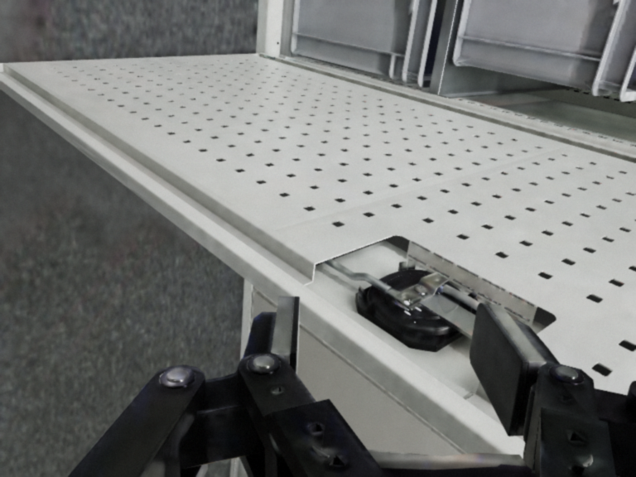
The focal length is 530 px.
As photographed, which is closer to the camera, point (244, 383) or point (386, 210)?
point (244, 383)

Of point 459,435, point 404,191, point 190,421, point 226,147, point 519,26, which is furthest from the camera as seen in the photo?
point 519,26

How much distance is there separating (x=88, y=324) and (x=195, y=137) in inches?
35.26

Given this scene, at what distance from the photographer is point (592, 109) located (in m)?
1.296

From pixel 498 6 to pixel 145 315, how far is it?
3.731 feet

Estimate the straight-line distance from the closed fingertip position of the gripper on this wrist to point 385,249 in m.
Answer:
0.288

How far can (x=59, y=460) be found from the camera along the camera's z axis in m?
1.458

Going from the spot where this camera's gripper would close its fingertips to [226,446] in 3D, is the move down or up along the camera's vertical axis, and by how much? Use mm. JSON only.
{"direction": "down", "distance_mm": 20}

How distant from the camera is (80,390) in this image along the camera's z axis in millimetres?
1414

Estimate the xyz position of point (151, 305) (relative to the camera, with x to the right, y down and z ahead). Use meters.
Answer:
(-0.458, 0.184, 1.458)

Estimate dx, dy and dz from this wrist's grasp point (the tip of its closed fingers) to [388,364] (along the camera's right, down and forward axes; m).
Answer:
(0.018, 0.045, 0.127)

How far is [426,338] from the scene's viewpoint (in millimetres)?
339

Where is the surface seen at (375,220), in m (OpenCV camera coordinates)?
(0.051, -0.016, 0.469)

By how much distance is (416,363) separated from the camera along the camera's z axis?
326 mm

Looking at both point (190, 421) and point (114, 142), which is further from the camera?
point (114, 142)

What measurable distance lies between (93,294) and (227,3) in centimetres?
78.3

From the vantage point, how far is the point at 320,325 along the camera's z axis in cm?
33.7

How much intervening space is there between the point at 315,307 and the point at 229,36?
43.95 inches

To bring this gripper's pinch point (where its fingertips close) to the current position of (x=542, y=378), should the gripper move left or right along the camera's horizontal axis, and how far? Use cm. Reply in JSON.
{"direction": "right", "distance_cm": 3.0}

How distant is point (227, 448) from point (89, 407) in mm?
1526

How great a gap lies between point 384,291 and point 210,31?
1.079 metres

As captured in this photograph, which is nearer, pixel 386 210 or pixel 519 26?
pixel 386 210

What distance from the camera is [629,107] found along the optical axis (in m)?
1.251

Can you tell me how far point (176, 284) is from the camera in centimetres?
148.7

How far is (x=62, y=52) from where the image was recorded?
106.8cm

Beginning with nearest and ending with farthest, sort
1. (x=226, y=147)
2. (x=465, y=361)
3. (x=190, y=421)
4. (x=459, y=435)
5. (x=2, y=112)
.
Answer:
(x=190, y=421), (x=459, y=435), (x=465, y=361), (x=226, y=147), (x=2, y=112)

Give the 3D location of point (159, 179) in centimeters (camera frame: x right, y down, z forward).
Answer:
(-16.8, -6.3, 55.9)
